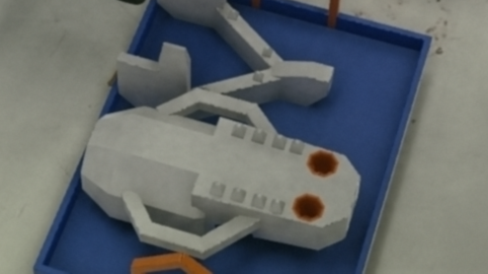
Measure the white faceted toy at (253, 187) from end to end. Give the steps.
Physical span ~ 10.4 cm
Opposite edges: (89, 141), (351, 216)
Span in the image = sqrt((351 - 89)**2 + (216 - 141)**2) = 273 px
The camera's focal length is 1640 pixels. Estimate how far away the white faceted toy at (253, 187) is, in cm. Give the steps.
Depth = focal length * physical span / span in the image = 1640 * 10.4 / 273 = 62.5 cm
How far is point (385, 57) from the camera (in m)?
0.698
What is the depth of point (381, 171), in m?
0.663
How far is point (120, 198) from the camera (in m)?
0.623
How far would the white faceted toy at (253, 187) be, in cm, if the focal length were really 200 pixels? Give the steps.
Depth = focal length * physical span / span in the image = 200 * 10.4 / 273 = 7.6 cm
